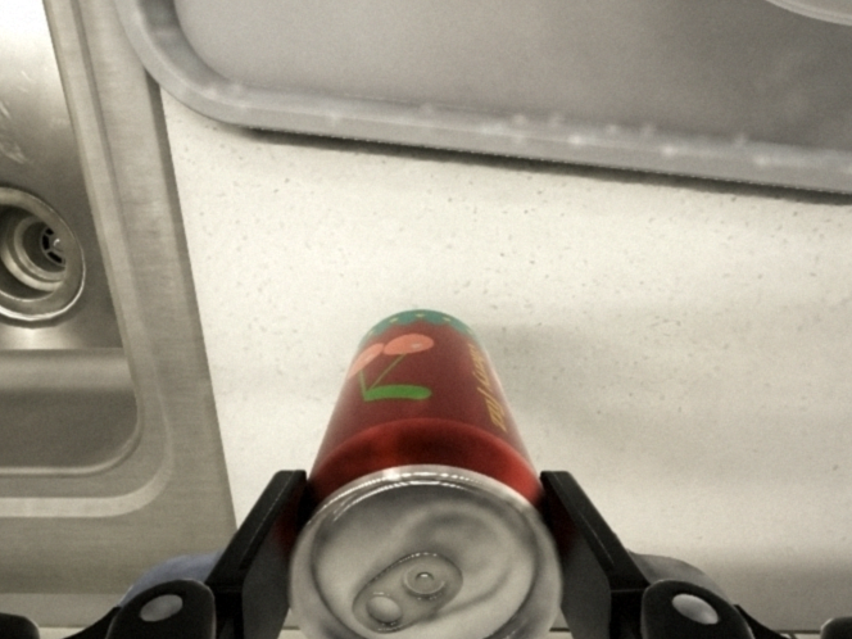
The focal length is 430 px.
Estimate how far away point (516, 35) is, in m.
0.207
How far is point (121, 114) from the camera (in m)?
0.220
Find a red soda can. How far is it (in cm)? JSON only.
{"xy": [425, 475], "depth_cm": 7.6}
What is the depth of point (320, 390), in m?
0.269
